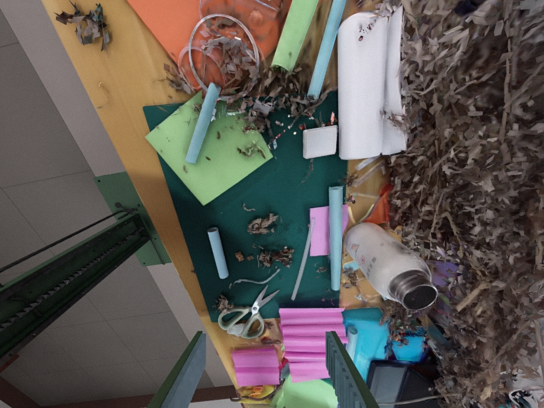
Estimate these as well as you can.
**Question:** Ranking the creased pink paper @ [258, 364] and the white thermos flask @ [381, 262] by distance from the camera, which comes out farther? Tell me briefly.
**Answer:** The creased pink paper, I'd say.

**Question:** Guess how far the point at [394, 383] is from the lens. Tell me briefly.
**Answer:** 41.2 cm from the camera.

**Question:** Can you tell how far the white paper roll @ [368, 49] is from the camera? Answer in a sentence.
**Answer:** It's roughly 19.2 cm from the lens.

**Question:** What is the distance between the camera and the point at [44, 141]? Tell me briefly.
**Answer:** 95.3 cm.

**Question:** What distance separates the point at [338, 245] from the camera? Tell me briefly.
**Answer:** 30.7 cm, roughly.

